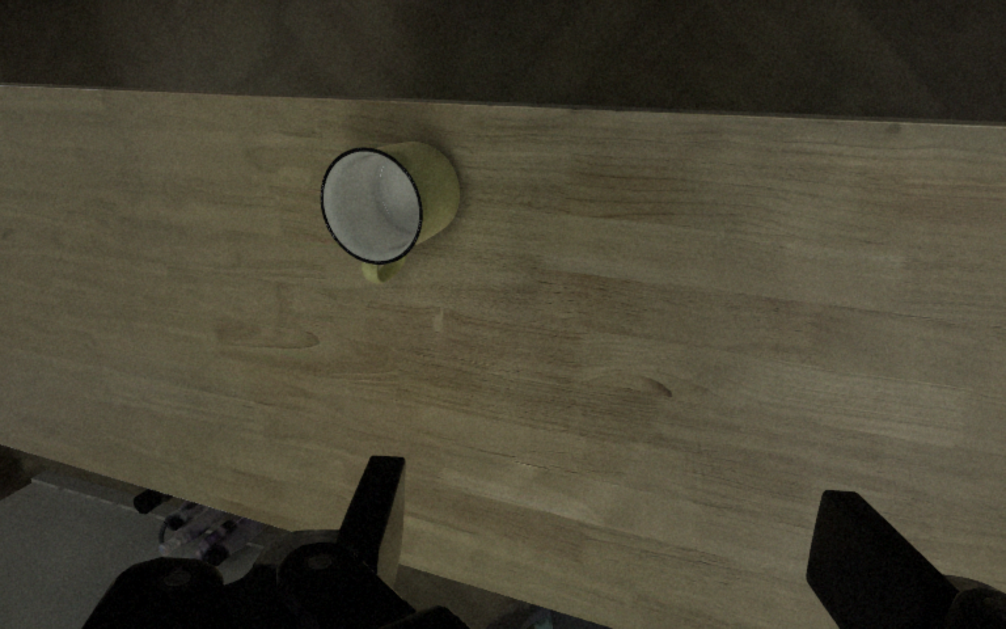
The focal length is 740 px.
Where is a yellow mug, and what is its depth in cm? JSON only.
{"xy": [355, 194], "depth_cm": 65.4}
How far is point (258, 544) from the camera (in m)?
1.96
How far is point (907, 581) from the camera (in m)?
0.12
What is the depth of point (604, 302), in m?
0.65
